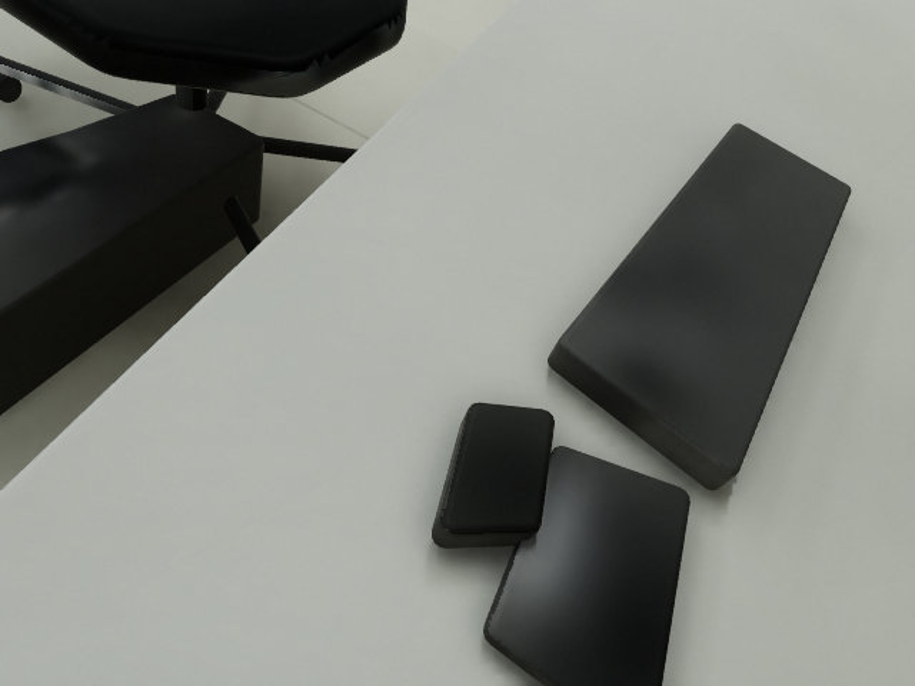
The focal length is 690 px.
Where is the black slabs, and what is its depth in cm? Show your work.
Location: (621, 582)
Edges: (535, 680), (571, 449)
Span in pixels = sqrt((571 - 535)^2 + (680 - 449)^2) = 234 px
True span ≈ 6.9 cm
Depth = focal length * true span / span in pixels = 690 * 6.9 / 234 = 20.3 cm
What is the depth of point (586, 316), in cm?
24.7
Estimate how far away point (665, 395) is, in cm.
23.4
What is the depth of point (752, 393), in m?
0.245
